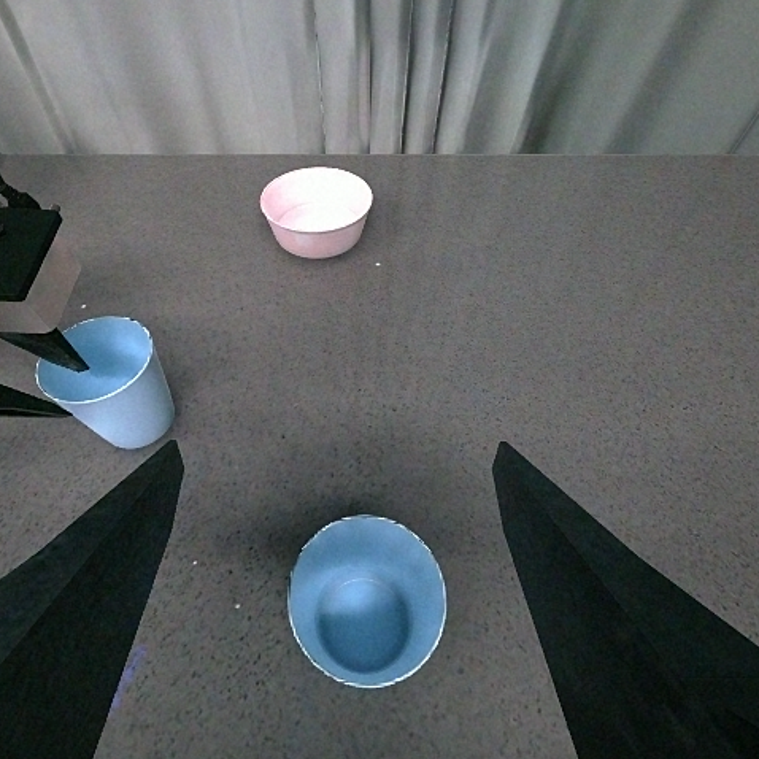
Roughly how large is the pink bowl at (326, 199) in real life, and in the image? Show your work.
True size ≈ 11.7 cm
Edge pixels: (263, 212), (368, 212)
Size in the image = 368 - 263 = 105 px
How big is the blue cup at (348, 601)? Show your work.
True size ≈ 7.9 cm
Edge pixels: (287, 601), (445, 601)
Size in the image = 445 - 287 = 158 px
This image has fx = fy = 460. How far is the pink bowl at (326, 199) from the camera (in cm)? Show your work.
Distance from the camera = focal length · true size / size in the image = 460 · 11.7 / 105 = 51.3 cm
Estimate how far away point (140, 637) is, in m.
0.292
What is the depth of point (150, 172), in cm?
62.6
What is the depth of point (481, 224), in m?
0.542
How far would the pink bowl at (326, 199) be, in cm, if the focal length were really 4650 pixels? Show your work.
Distance from the camera = focal length · true size / size in the image = 4650 · 11.7 / 105 = 518.1 cm
